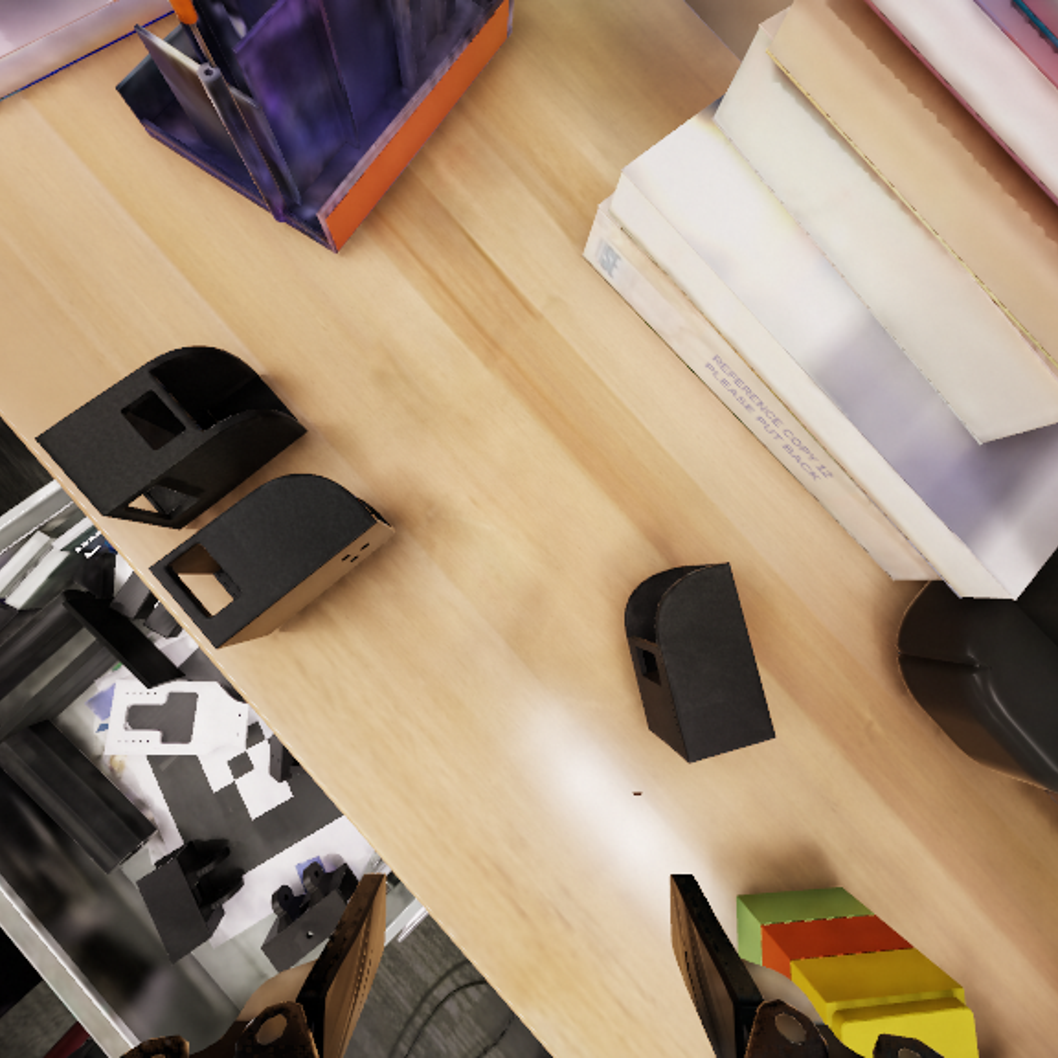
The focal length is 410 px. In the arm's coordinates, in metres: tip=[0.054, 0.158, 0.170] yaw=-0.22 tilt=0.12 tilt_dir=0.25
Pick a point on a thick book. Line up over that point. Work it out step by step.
Thick book: at (987, 364)
Where the gripper would land: (508, 765)
Error right in the picture ≈ 0.203 m
Error up in the picture ≈ 0.191 m
Picture right, in the arm's axes = (cos(yaw), sin(yaw)) = (cos(-0.22), sin(-0.22)) = (0.976, -0.218)
Picture up, in the arm's axes = (-sin(yaw), cos(yaw)) = (0.218, 0.976)
Move = error right * picture right + error up * picture up = 0.203 * (0.976, -0.218) + 0.191 * (0.218, 0.976) = (0.240, 0.142) m
Target = tip + move = (0.054, 0.158) + (0.240, 0.142) = (0.294, 0.300) m
Length of the move = sqrt(0.240^2 + 0.142^2) = 0.279 m
Lined up before moving (within 0.02 m)? 0.279 >= 0.02, so no
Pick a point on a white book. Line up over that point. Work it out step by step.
White book: at (733, 241)
Where the gripper would land: (508, 765)
Error right in the picture ≈ 0.105 m
Error up in the picture ≈ 0.261 m
Picture right, in the arm's axes = (cos(yaw), sin(yaw)) = (cos(-0.22), sin(-0.22)) = (0.976, -0.218)
Picture up, in the arm's axes = (-sin(yaw), cos(yaw)) = (0.218, 0.976)
Move = error right * picture right + error up * picture up = 0.105 * (0.976, -0.218) + 0.261 * (0.218, 0.976) = (0.159, 0.232) m
Target = tip + move = (0.054, 0.158) + (0.159, 0.232) = (0.213, 0.390) m
Length of the move = sqrt(0.159^2 + 0.232^2) = 0.281 m
Lined up before moving (within 0.02 m)? 0.281 >= 0.02, so no
